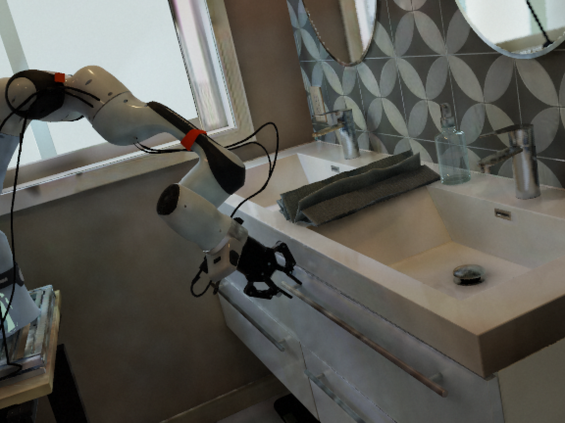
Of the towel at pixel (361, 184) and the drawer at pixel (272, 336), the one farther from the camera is the drawer.
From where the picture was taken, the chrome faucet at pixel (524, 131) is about 4 ft away.
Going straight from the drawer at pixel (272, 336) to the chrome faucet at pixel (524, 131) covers 3 ft.
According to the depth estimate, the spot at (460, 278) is 4 ft from the camera.
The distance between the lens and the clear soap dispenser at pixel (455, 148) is 5 ft.
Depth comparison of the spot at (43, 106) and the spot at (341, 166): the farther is the spot at (341, 166).
